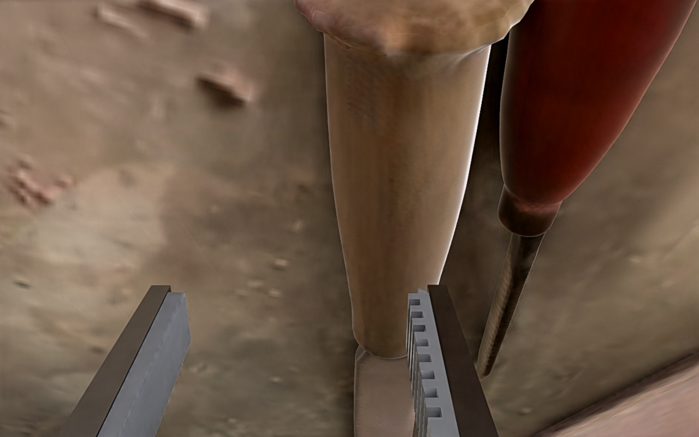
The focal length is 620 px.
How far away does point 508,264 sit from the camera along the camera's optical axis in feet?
0.59

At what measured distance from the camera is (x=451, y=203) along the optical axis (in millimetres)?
136

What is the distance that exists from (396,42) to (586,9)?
0.03 metres

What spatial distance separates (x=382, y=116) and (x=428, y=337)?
0.04 meters

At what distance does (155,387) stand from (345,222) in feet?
0.20

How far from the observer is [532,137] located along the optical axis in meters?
0.13

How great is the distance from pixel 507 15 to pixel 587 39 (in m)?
0.02

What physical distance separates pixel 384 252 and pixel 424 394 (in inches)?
2.12

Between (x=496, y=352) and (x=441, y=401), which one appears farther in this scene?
(x=496, y=352)

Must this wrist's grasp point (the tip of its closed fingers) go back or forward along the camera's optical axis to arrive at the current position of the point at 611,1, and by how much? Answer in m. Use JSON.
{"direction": "back", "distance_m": 0.018}

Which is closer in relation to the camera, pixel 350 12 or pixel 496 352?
pixel 350 12

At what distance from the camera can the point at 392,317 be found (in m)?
0.17

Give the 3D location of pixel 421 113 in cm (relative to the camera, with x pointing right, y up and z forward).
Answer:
(1.3, 1.9, 11.1)

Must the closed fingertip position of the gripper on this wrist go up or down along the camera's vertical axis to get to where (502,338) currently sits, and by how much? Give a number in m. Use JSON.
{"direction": "down", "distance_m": 0.019}

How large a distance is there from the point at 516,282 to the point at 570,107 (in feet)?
0.22

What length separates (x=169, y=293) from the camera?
0.12 m

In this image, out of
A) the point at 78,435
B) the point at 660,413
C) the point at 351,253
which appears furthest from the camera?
the point at 660,413

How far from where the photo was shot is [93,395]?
0.09 m

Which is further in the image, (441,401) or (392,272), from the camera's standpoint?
(392,272)

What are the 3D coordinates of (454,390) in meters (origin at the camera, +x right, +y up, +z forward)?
(0.015, -0.025, 0.091)

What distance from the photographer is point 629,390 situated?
237mm

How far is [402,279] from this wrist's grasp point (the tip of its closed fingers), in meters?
0.04

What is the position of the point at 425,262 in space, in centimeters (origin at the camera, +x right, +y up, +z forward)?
(1.8, -1.0, 14.8)

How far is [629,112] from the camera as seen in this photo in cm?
12.4

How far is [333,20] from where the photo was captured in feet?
0.33

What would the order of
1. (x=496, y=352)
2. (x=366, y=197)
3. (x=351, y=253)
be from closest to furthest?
(x=366, y=197) < (x=351, y=253) < (x=496, y=352)

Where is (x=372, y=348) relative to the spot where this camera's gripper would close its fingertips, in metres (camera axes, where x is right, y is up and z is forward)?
(0.016, -0.020, 0.065)
